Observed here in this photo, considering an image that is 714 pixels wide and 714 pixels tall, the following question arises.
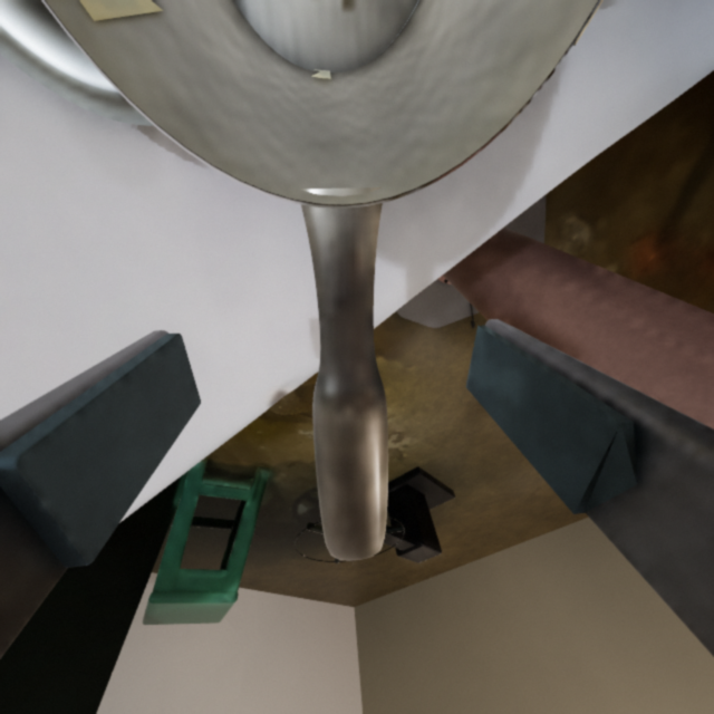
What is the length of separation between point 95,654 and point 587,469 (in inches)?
53.59

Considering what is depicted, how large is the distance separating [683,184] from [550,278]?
0.832 meters

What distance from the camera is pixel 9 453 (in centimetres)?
3.4

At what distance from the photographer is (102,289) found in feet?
0.412

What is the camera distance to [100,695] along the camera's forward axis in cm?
76.1

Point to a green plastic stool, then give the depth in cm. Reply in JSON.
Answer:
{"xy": [215, 600], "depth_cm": 95.8}

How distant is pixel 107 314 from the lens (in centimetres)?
13.2

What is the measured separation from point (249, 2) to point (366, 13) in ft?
0.091

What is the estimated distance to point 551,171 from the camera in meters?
0.118

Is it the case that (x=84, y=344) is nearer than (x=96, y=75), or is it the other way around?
(x=96, y=75)

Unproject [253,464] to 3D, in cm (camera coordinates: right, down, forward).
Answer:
(-50.1, 52.3, 135.7)

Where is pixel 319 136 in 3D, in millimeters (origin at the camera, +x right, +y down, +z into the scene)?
(-7, -44, 56)

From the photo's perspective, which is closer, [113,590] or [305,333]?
[305,333]

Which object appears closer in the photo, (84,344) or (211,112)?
(211,112)

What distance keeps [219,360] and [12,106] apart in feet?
0.363

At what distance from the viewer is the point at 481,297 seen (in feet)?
1.865

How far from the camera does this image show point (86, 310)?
0.130m

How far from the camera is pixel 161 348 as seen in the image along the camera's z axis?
6.2cm
